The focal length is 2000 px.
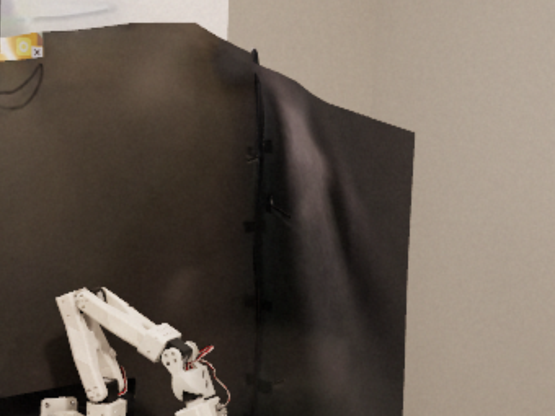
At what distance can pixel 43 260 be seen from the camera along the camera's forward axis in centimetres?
268.6

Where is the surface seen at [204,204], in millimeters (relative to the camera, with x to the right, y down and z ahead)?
(-100, -4, 2754)

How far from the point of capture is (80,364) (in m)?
2.537

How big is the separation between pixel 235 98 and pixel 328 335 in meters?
0.360

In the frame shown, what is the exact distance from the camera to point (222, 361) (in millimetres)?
2768

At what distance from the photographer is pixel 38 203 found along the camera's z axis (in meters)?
2.678

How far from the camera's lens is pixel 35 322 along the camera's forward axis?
2.679 metres

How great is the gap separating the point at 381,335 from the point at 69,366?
0.483m

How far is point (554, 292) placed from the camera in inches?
163.56

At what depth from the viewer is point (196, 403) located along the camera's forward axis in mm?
2513

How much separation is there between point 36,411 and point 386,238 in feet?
1.992

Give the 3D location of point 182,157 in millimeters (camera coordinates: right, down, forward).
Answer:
(-130, -69, 2729)

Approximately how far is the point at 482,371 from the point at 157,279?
174.1 cm

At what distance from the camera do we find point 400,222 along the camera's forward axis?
2.412m

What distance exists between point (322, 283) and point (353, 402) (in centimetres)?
17.3

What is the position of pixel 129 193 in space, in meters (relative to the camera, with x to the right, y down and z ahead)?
(-0.202, -0.020, 2.737)

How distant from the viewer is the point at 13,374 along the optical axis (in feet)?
8.721

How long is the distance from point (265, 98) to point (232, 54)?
0.085 metres
